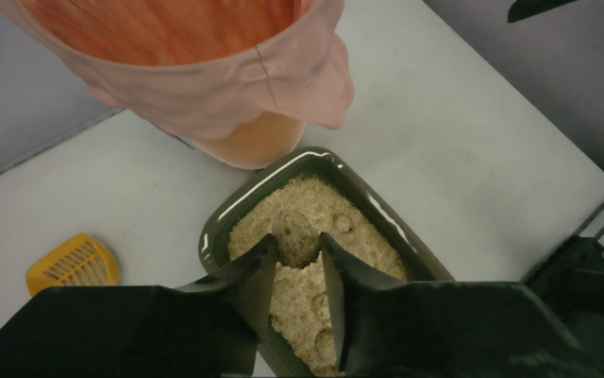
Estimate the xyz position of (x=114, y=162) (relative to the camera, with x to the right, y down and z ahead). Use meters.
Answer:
(-0.359, -0.052, 0.355)

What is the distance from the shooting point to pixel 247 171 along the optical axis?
1.180ft

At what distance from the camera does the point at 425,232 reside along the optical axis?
0.346m

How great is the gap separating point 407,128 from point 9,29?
0.636 meters

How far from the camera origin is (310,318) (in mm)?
285

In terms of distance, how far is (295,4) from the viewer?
22.5cm

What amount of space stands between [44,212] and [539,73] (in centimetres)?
105.1

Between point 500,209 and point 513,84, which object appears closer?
point 500,209

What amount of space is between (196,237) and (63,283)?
22.2 cm

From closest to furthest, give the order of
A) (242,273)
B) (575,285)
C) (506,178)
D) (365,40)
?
(242,273)
(575,285)
(506,178)
(365,40)

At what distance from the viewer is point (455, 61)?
1.419 ft

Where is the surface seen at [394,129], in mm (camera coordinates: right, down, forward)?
(194, -124, 389)

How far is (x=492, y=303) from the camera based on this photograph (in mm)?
30

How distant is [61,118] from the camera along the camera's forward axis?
0.360 metres

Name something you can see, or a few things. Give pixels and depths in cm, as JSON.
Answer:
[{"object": "yellow litter scoop", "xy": [36, 270], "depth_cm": 28.7}]

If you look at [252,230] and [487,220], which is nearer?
[252,230]

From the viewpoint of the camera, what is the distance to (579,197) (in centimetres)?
37.2

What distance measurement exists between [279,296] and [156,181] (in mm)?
307
